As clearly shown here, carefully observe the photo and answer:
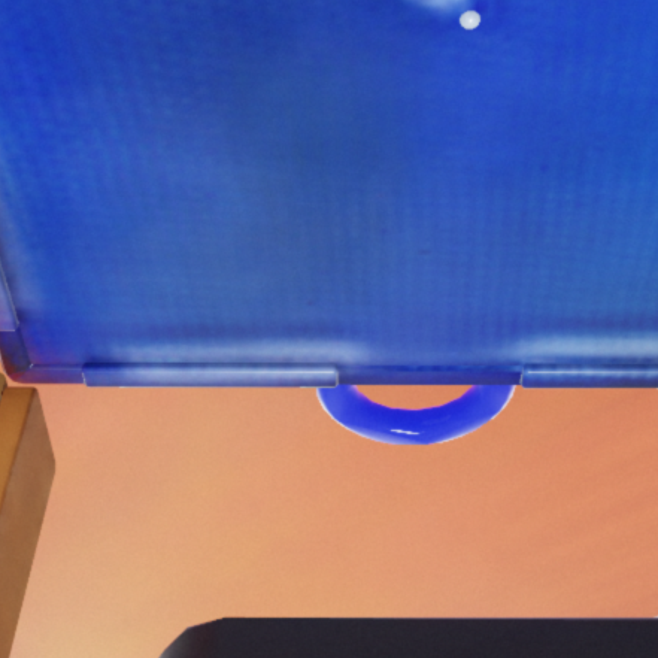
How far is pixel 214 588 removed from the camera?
217 mm

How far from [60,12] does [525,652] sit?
0.170ft

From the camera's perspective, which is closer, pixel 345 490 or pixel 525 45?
pixel 525 45

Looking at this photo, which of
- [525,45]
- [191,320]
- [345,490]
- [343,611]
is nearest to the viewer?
[525,45]

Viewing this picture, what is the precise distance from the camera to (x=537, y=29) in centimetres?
7.4

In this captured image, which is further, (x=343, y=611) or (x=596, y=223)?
(x=343, y=611)

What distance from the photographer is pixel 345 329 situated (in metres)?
0.095

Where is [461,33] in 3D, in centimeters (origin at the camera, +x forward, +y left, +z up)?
(7.4, -0.9, 1.9)

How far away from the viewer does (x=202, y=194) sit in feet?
0.277

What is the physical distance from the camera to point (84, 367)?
3.85 inches

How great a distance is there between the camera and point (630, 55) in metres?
0.075

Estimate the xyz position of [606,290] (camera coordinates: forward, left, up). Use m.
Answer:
(0.092, -0.022, 0.003)

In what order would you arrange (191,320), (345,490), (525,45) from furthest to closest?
(345,490) → (191,320) → (525,45)

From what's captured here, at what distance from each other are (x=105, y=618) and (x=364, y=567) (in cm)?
5.5

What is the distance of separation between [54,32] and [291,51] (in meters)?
0.015

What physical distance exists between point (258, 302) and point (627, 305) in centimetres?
3.0

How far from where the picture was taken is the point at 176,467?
18.7cm

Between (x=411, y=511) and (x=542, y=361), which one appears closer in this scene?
(x=542, y=361)

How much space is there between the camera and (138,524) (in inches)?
7.89

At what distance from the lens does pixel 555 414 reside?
0.579 feet

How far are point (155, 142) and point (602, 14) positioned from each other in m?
0.031

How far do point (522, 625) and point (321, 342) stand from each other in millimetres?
58

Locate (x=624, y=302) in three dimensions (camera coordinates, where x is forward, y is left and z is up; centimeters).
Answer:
(9.3, -2.4, 0.2)
